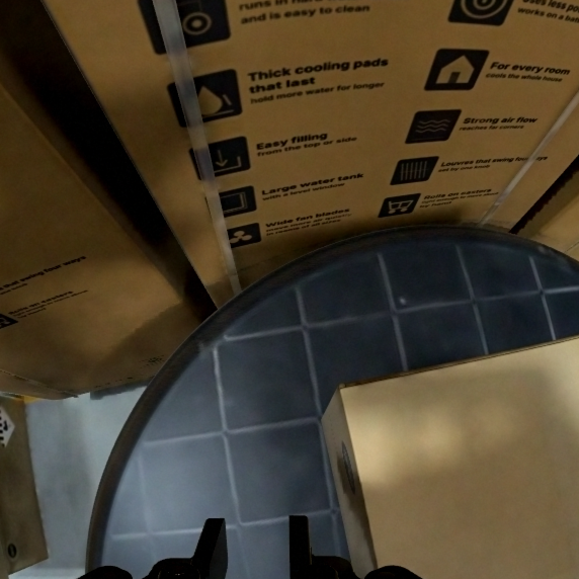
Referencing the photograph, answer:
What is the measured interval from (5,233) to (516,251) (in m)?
0.559

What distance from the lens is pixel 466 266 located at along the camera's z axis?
1.615ft

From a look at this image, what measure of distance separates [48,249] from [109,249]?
62mm

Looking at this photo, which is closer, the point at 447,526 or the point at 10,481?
the point at 447,526

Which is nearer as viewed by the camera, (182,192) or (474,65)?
(474,65)

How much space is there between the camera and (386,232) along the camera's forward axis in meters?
0.520

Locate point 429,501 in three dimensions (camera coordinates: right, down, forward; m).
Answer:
(0.075, 0.108, 0.197)

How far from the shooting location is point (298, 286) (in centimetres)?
48.4

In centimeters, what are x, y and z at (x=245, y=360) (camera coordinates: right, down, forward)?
(-4.7, 7.6, 45.6)

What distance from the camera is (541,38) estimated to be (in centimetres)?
25.1

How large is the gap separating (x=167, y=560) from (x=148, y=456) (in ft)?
1.125

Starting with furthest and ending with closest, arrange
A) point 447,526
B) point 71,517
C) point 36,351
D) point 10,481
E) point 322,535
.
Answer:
point 71,517, point 10,481, point 36,351, point 322,535, point 447,526

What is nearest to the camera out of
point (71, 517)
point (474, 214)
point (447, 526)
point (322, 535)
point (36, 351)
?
point (447, 526)

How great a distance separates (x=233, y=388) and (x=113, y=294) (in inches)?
7.54

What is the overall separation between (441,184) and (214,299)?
0.350 m

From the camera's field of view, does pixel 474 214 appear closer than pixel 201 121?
No

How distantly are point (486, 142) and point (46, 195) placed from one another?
39.2 centimetres

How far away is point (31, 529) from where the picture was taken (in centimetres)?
92.4

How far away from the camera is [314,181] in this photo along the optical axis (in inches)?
15.72

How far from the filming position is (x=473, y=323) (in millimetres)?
467

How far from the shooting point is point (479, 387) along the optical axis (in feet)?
0.716

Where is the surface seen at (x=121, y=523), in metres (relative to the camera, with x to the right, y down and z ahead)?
(-0.184, 0.250, 0.393)

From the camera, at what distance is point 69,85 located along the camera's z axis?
0.307 meters
